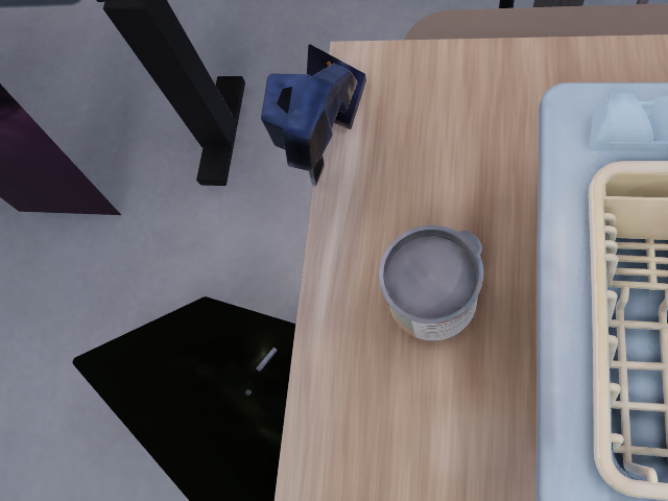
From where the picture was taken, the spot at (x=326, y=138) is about 0.47 metres away.
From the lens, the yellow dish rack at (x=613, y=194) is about 0.39 metres away.
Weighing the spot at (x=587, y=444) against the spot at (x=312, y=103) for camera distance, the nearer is the spot at (x=587, y=444).
